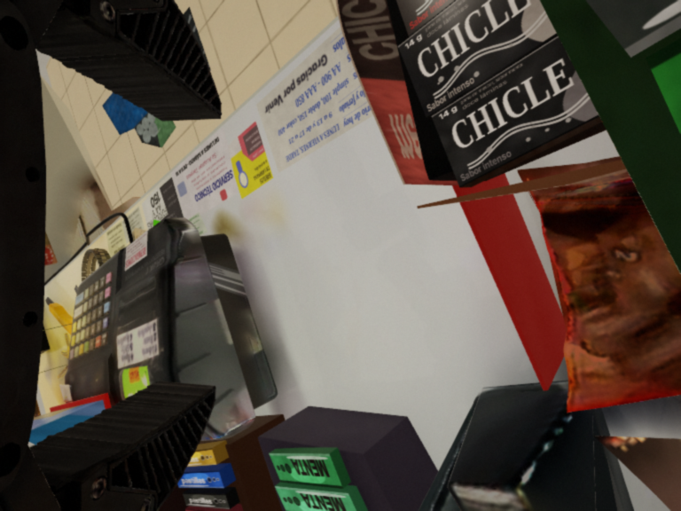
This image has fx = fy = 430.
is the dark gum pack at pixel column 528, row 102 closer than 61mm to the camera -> no
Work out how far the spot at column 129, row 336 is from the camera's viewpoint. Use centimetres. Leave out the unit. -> 41.9
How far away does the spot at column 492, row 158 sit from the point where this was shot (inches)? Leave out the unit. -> 6.3
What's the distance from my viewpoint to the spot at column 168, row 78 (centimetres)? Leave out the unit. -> 13.6
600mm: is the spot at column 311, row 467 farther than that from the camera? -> no
